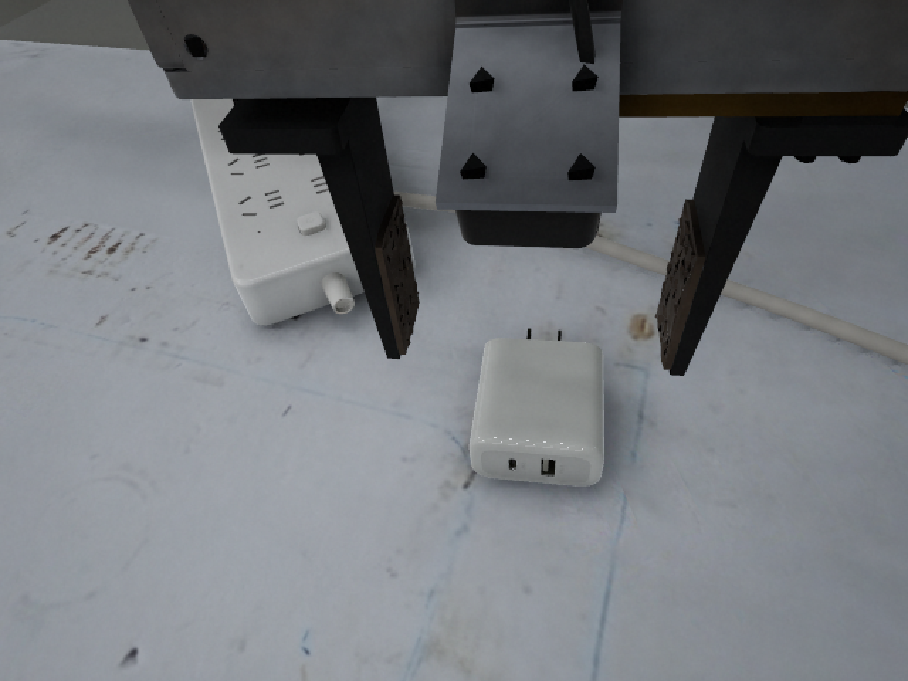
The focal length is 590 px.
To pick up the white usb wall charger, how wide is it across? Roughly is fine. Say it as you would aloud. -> five centimetres
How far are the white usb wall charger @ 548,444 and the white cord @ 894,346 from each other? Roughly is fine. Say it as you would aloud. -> fifteen centimetres
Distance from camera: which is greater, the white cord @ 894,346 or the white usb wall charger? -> the white cord
